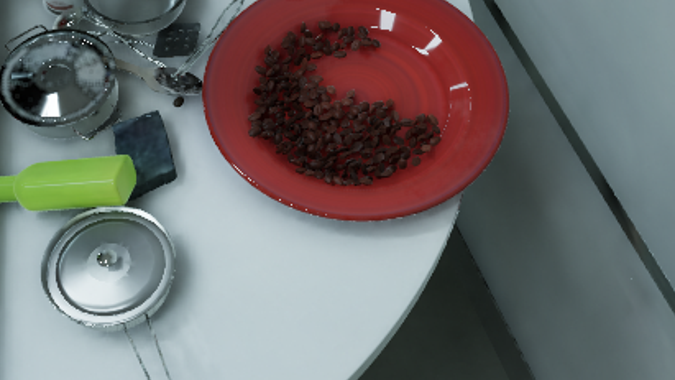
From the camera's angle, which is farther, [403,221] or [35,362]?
[403,221]

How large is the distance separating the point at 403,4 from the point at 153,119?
252 mm

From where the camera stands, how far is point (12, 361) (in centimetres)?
65.8

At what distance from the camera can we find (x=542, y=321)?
123.2 cm

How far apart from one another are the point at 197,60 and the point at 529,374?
2.497 ft

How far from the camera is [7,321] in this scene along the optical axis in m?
0.674

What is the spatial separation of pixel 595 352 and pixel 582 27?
41.9 cm

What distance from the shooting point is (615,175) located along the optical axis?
0.926 m

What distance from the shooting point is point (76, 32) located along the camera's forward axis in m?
0.771

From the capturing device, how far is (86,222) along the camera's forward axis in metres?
0.687

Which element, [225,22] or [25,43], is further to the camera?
[225,22]

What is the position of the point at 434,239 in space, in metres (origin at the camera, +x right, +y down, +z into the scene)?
(0.077, 0.039, 0.725)

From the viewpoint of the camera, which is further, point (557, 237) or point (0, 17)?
point (557, 237)

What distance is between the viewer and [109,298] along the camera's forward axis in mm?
650

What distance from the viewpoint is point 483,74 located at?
2.583 ft

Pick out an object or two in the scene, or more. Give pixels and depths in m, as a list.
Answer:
- green bottle (119, 181): 0.685 m
- red plate (427, 60): 0.815 m

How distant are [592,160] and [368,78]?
296 millimetres

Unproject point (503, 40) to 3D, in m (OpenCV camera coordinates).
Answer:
(0.199, -0.179, 1.094)
